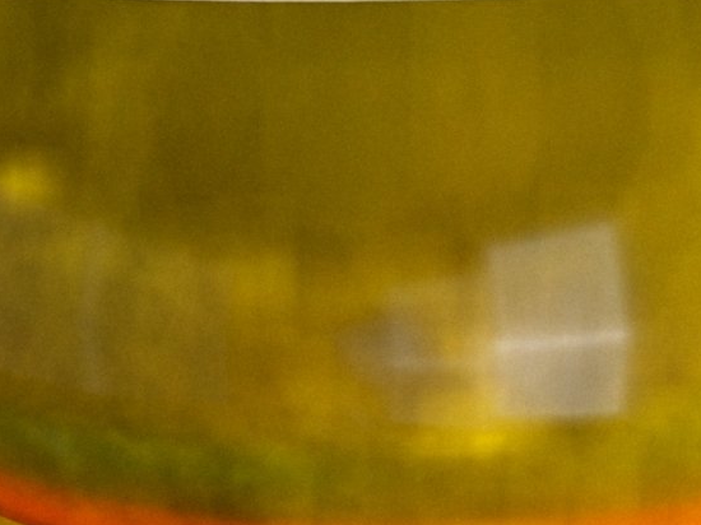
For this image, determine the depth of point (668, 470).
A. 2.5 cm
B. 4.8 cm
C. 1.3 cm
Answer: B
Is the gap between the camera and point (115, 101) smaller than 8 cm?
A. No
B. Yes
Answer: B
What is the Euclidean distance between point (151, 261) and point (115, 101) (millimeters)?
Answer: 6 mm
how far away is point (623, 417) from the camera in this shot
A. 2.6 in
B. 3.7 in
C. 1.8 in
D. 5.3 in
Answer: C
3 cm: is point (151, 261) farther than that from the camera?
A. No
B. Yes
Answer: B
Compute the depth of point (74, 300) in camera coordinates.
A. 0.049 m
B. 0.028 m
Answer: A
